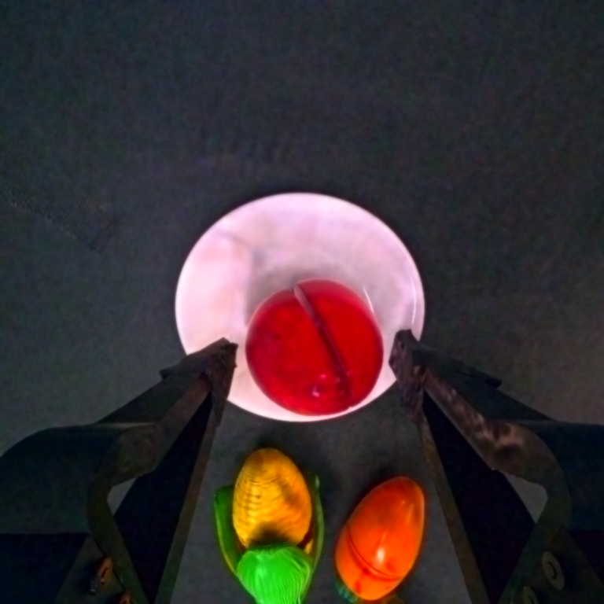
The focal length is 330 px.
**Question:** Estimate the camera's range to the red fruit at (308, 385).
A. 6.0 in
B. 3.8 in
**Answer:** B.

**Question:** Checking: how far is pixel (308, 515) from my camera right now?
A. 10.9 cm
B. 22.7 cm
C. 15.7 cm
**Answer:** C.

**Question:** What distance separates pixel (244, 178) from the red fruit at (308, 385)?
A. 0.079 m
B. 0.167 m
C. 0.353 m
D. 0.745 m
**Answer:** A.

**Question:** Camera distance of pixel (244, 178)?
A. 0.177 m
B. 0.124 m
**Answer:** B.

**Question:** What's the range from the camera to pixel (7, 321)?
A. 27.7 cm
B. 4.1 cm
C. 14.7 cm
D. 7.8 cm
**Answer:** C.

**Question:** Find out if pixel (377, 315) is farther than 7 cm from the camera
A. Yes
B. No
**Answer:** A.

